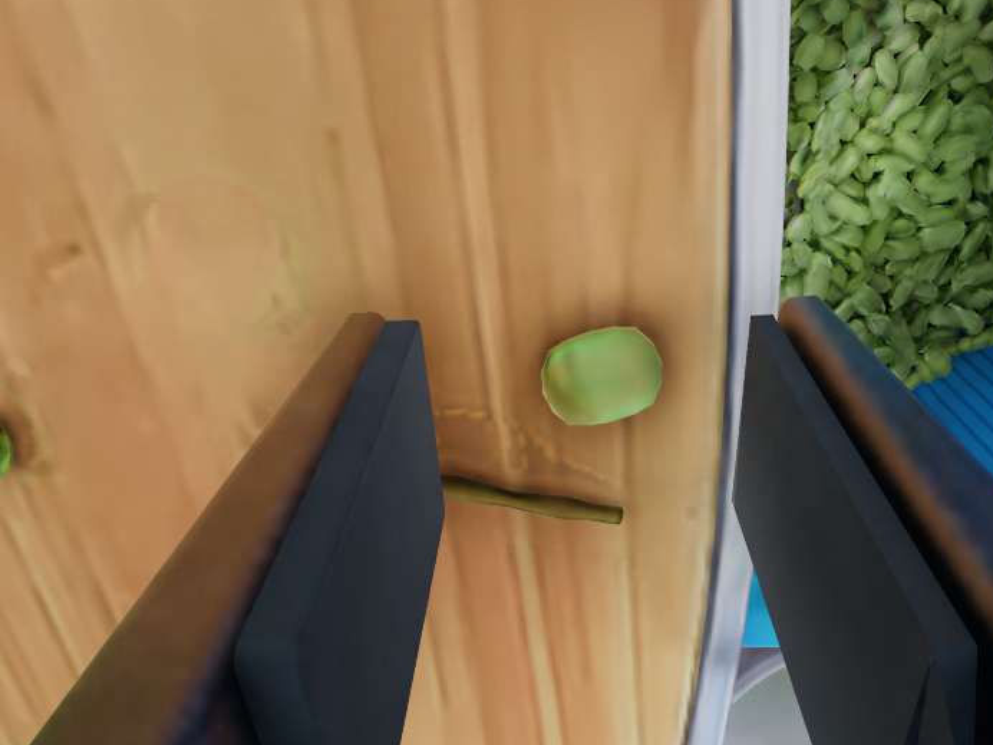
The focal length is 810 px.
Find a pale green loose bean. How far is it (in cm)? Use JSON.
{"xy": [597, 358], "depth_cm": 8.8}
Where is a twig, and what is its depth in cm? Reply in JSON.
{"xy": [556, 505], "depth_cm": 10.2}
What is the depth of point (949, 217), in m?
0.365
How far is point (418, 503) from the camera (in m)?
0.070
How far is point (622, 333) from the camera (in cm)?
8.9
